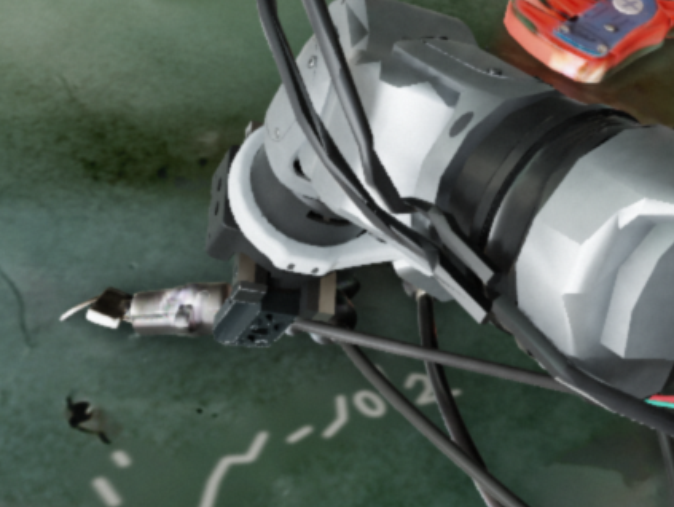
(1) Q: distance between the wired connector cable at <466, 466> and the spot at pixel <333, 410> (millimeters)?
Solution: ~85 mm
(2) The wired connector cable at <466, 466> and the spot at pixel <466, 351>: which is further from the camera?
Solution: The spot at pixel <466, 351>
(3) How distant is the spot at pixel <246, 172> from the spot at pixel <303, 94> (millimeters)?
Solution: ~134 mm
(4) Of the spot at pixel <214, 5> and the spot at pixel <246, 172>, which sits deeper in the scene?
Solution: The spot at pixel <214, 5>
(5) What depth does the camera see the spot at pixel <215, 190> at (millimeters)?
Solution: ~442 mm
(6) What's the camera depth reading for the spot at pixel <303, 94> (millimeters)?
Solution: ~285 mm
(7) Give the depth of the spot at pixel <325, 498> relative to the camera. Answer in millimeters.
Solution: ~496 mm
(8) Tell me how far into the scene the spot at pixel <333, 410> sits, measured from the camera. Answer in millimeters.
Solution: ~523 mm
